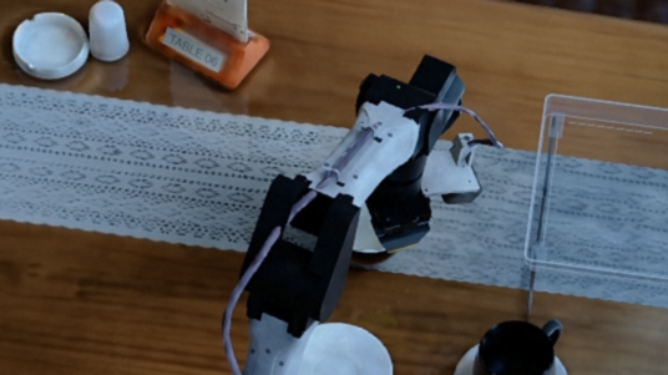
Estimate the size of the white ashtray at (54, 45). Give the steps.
True size: about 9.2 cm
Endpoints: (12, 45), (88, 45)
Size in pixels = 88 - 12 = 76 px
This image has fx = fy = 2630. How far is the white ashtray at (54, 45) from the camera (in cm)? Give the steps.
Distance = focal length * true size / size in pixels = 2630 * 9.2 / 76 = 318.4 cm
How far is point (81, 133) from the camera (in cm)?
315.3
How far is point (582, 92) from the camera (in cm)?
321.1
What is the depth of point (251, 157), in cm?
314.2
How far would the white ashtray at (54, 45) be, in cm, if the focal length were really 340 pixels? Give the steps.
Distance = focal length * true size / size in pixels = 340 * 9.2 / 76 = 41.2 cm
